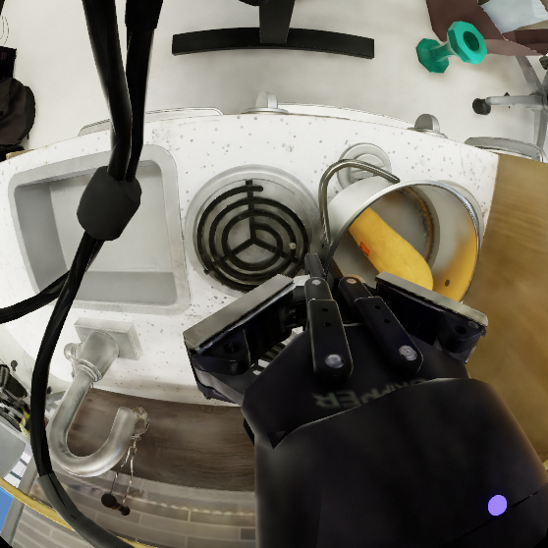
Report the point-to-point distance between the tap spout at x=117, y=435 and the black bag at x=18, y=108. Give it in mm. 1086
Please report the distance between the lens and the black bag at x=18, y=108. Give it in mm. 478
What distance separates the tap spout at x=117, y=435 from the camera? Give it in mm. 168
